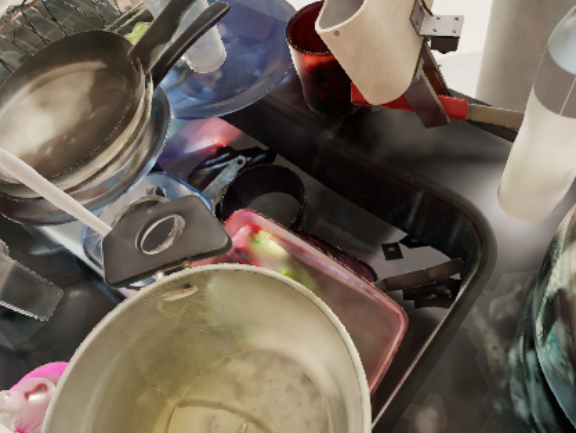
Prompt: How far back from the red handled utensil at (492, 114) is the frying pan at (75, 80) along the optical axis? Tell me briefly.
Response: Roughly 10.7 cm farther from the camera.

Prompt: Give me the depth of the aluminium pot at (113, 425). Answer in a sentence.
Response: The camera is 29.4 cm from the aluminium pot at (113, 425).

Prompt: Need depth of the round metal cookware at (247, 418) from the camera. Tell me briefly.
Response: 31.7 cm or so.

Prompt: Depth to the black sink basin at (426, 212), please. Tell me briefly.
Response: Around 53.3 cm.

